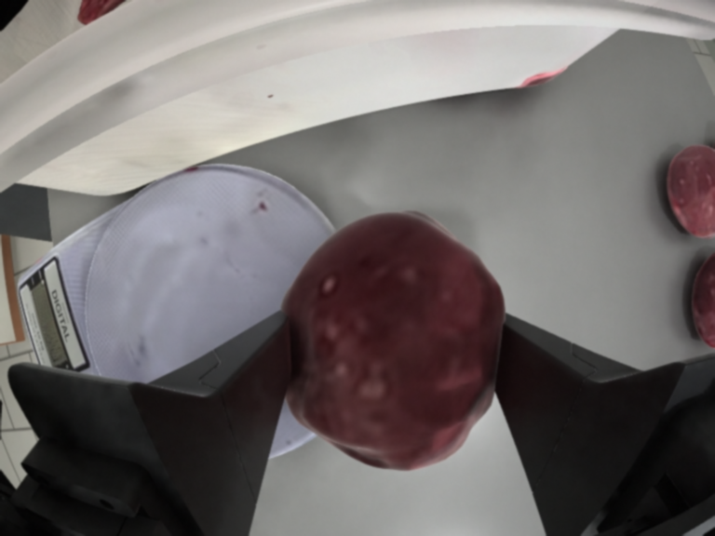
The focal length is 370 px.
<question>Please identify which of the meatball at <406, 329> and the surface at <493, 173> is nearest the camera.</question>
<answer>The meatball at <406, 329></answer>
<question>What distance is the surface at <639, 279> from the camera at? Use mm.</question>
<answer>197 mm</answer>
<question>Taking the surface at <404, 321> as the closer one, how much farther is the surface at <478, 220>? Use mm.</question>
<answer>112 mm</answer>
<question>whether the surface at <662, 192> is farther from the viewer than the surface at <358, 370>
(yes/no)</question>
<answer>Yes</answer>
